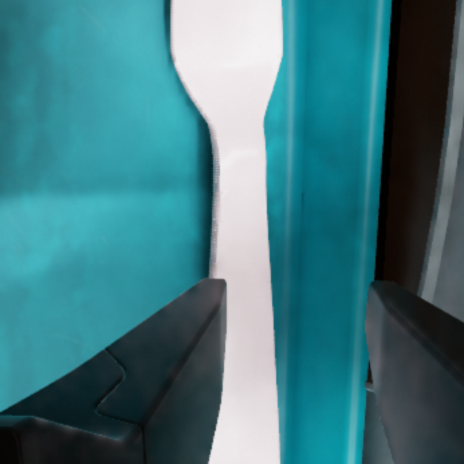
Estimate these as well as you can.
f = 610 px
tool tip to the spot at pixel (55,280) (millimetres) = 51
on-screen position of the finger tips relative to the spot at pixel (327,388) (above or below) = above
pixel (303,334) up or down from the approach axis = down
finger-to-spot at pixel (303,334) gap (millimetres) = 44
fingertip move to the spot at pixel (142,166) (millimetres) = left: 31, up: 19 and forward: 26
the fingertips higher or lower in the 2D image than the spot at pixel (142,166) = lower
